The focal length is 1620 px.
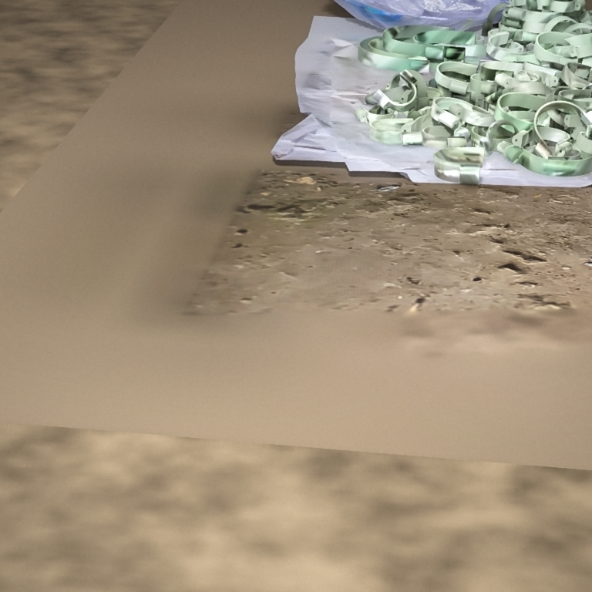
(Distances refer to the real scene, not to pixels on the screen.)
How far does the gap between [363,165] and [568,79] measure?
1.688ft

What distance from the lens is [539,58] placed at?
3.025 metres

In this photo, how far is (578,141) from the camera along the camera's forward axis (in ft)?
8.304

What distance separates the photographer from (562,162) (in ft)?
8.163

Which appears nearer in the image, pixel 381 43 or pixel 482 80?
pixel 482 80

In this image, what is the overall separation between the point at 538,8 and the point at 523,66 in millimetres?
424

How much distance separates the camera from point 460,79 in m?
2.802

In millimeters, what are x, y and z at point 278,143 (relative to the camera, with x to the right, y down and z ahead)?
(-28, -243, 2578)

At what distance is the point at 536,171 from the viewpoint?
2.516 meters

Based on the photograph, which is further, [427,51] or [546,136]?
[427,51]

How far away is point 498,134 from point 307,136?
320 millimetres

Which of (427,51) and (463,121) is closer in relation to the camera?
(463,121)

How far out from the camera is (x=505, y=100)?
8.771 feet

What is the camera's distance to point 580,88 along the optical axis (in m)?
2.789

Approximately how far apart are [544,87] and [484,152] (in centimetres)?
25.0

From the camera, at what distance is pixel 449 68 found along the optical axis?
2833 mm

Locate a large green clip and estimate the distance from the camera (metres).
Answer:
(403, 31), 3.185 metres

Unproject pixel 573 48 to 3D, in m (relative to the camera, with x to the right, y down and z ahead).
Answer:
(0.512, -0.456, 2.989)
